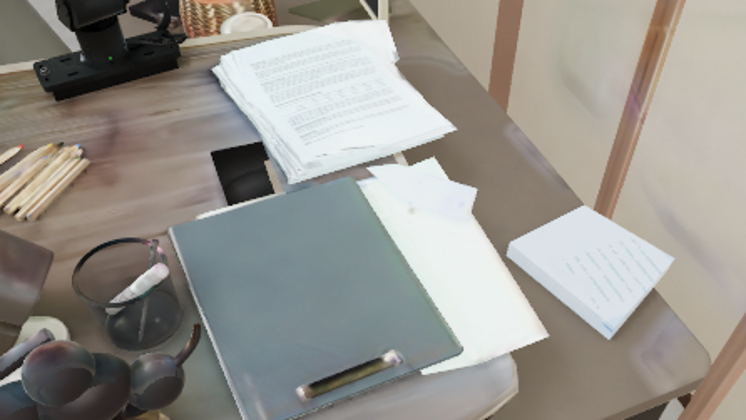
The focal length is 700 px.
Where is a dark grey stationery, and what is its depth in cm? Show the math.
Position in the image: (332, 280)
Opposite edges: (209, 335), (403, 254)
Apparent span = sqrt((403 - 209)^2 + (335 - 254)^2) = 210 px
True span: about 23.8 cm
Depth = focal length * true span / apparent span = 700 * 23.8 / 210 = 79.3 cm
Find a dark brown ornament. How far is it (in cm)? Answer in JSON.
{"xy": [112, 414], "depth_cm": 60.2}
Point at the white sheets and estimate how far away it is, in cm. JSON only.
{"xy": [482, 323], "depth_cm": 78.7}
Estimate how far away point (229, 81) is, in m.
1.034
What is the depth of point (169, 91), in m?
1.036
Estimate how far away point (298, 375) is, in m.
0.728
